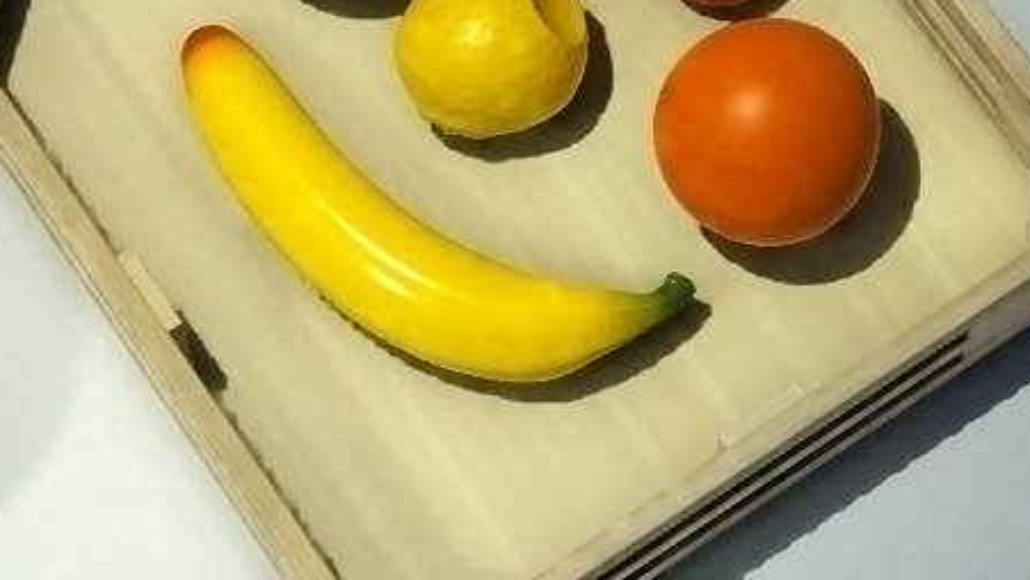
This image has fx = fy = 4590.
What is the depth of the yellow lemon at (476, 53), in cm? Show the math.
Real size ~ 6.3 cm
Edges: (406, 89), (579, 2)
Size in pixels = sqrt((579 - 406)**2 + (89 - 2)**2) = 194 px
Distance = focal length * real size / size in pixels = 4590 * 6.3 / 194 = 149.1 cm
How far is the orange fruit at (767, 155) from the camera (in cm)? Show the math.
Real size ~ 7.1 cm
Edges: (767, 18), (767, 246)
Size in pixels = 246 - 18 = 228 px
Distance = focal length * real size / size in pixels = 4590 * 7.1 / 228 = 142.9 cm
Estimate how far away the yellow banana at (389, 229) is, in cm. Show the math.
Real size ~ 15.2 cm
Edges: (196, 124), (611, 349)
Size in pixels = sqrt((611 - 196)**2 + (349 - 124)**2) = 472 px
Distance = focal length * real size / size in pixels = 4590 * 15.2 / 472 = 147.8 cm
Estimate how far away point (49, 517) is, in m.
1.436
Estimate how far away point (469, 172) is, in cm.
147.9
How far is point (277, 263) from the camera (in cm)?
146.6
